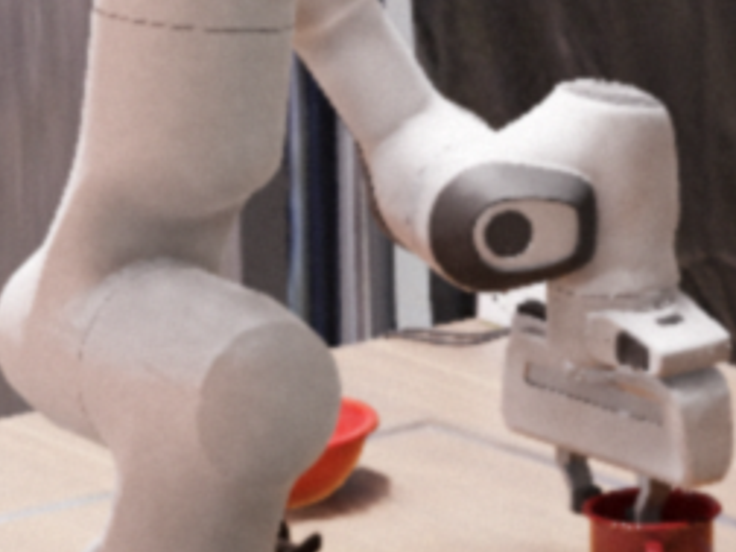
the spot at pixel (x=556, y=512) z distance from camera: 4.03 m.
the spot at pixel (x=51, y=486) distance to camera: 4.12 m.
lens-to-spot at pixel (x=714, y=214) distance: 4.37 m.
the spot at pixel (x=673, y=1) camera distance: 4.36 m.
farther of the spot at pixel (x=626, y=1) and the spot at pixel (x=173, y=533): The spot at pixel (x=626, y=1).
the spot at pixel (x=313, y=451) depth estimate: 3.07 m.
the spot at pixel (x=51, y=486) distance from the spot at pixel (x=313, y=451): 1.07 m.
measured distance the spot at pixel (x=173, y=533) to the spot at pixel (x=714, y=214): 1.34 m.
